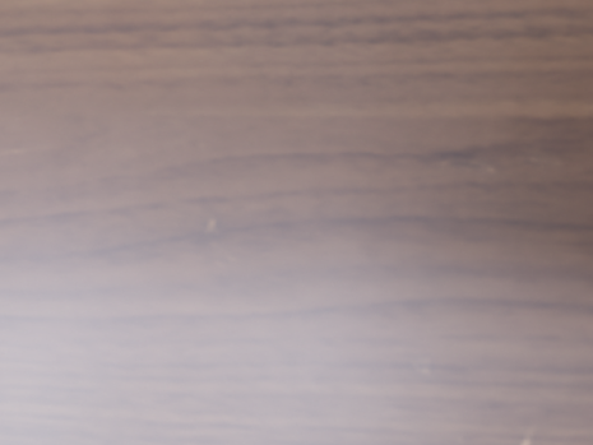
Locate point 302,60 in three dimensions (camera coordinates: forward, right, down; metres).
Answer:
(0.342, 0.002, -0.040)

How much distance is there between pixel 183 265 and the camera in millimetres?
347

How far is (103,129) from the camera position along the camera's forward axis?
0.351m

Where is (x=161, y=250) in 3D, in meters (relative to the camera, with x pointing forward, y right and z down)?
(0.348, -0.034, 0.007)

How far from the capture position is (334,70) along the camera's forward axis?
341mm

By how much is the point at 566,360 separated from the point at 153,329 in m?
0.102

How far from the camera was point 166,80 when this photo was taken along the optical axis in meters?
0.348

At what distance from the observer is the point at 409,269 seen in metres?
0.338

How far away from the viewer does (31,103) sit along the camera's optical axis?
1.161ft

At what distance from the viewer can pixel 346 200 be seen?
1.117ft

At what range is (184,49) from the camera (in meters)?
0.347

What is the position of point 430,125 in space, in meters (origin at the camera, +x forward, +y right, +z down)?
(0.337, 0.032, -0.023)

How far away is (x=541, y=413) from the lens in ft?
1.091
